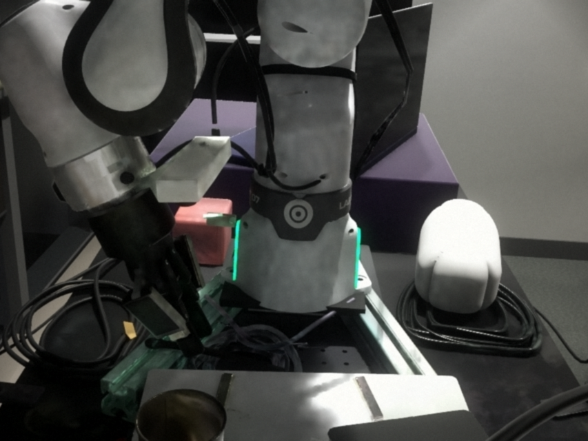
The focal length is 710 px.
| additional distance the white case at pixel x=472, y=237 beyond the grey cable coil at pixel x=276, y=353 | 16 cm |
| depth reading for the thick dark curved tube at pixel x=540, y=414 | 12 cm |
| the grey cable coil at pixel x=276, y=353 to point x=47, y=384 straight line | 24 cm |
| farther object (point x=134, y=216 | the black cable coil at pixel x=69, y=369) | the black cable coil at pixel x=69, y=369 |
